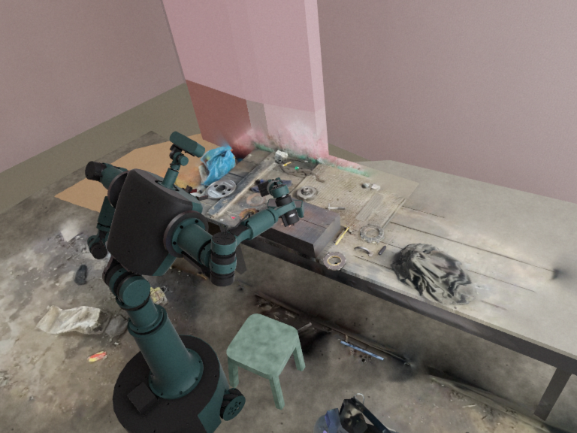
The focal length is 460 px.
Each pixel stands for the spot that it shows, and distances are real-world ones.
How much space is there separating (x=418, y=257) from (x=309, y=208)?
0.57 meters

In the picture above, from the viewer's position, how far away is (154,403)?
6.485ft

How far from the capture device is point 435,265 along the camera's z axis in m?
1.89

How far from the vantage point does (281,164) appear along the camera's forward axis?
2.62m

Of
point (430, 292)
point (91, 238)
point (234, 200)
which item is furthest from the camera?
point (234, 200)

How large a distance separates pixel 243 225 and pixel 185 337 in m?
1.04

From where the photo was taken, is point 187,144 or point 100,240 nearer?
point 187,144

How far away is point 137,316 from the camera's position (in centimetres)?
171.4

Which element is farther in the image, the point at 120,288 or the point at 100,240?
the point at 100,240

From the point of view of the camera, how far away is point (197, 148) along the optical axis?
1540 millimetres

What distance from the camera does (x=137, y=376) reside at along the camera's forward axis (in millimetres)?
2093

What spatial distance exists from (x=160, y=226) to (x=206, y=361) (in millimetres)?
892

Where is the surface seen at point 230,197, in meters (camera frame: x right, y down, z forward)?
(-0.314, -0.103, 2.455)

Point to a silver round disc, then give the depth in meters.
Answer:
[214, 194], 2.499 meters

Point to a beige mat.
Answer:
(344, 174)

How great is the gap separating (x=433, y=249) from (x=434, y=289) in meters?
0.20

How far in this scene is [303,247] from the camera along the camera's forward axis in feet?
6.79

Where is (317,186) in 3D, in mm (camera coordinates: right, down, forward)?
(156, -164, 2456)

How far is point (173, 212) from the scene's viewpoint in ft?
4.85

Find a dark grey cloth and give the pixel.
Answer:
(424, 277)
